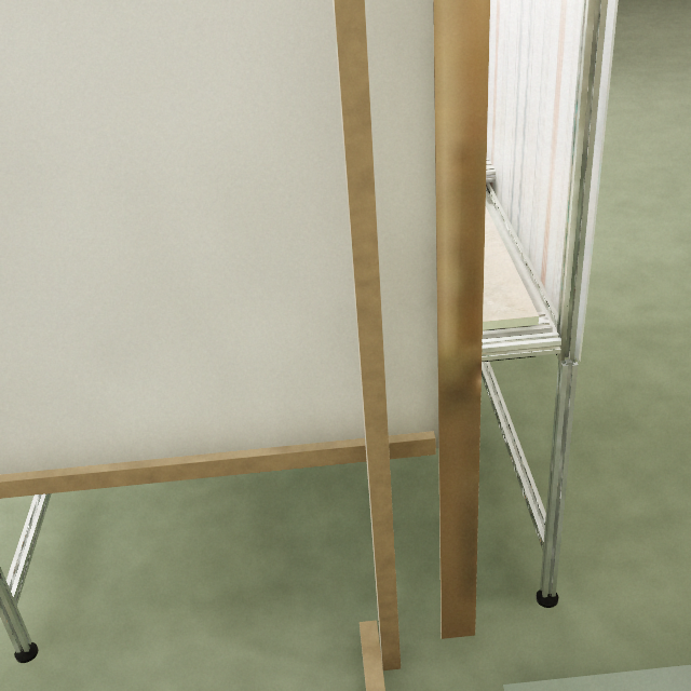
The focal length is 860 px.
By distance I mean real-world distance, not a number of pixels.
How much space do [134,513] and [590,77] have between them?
5.380 feet

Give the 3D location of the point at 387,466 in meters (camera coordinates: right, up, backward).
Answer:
(0.075, -0.220, -1.564)

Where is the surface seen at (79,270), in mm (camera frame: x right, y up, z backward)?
(-429, 121, -1393)

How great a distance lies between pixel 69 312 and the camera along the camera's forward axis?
1.435 metres

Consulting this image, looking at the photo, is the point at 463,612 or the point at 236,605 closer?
the point at 463,612

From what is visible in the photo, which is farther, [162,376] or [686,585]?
[686,585]

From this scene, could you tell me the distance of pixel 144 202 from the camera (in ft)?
4.377

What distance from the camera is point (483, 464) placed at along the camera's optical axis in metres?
2.418

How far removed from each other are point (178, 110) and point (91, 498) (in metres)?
1.466

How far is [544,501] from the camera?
228.3 centimetres

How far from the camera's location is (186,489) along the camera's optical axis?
7.933ft

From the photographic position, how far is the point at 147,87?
4.061 feet

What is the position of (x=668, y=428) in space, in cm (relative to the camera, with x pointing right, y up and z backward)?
(93.3, -23.8, -249.2)

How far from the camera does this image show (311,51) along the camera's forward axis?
48.10 inches

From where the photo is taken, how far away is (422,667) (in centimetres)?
188.9

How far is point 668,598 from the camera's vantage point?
1996 mm

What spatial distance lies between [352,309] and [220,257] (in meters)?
0.238

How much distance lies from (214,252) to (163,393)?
0.301 metres

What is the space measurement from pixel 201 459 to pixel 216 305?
0.315m

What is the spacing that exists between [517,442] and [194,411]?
98.2 centimetres

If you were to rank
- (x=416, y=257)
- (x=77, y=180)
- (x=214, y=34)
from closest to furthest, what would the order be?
(x=214, y=34) < (x=77, y=180) < (x=416, y=257)

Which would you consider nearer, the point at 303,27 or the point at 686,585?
the point at 303,27

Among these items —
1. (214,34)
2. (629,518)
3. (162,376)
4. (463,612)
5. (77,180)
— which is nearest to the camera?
(214,34)
